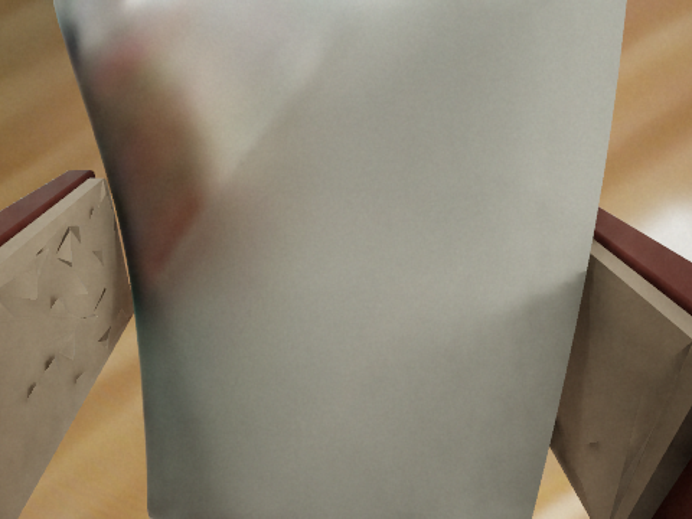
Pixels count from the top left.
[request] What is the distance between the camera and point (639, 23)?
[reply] 7.8 in.
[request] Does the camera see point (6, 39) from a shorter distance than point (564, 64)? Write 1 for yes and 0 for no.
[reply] 0
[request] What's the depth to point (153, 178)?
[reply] 2.4 in.
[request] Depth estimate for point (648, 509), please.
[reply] 1.6 in.
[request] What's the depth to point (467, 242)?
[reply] 1.8 in.
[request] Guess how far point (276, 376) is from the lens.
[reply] 2.0 in.
